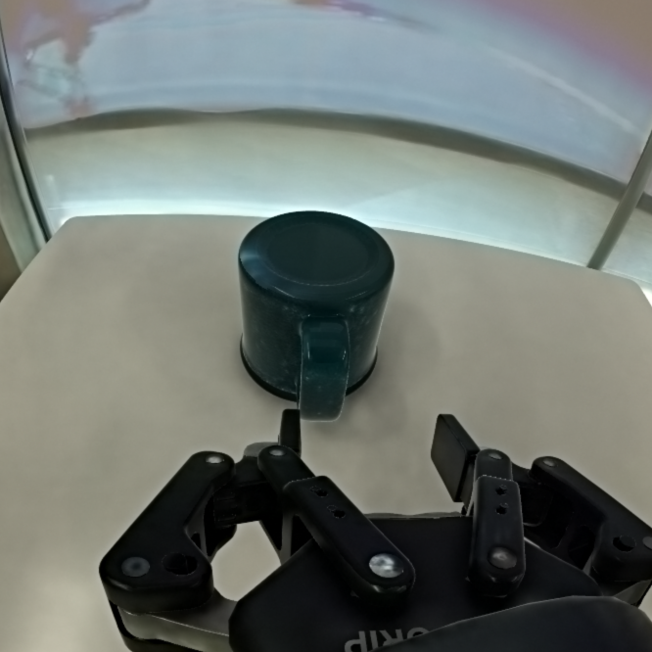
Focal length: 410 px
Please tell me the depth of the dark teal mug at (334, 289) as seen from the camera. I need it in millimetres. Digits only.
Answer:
215
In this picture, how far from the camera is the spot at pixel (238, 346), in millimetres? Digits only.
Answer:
303
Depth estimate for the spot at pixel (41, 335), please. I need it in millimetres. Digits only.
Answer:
293
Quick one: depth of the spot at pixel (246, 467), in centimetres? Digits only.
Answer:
11.8
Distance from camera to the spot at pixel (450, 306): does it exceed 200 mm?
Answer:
Yes
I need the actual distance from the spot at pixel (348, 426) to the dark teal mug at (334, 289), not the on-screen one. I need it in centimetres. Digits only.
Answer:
9.9
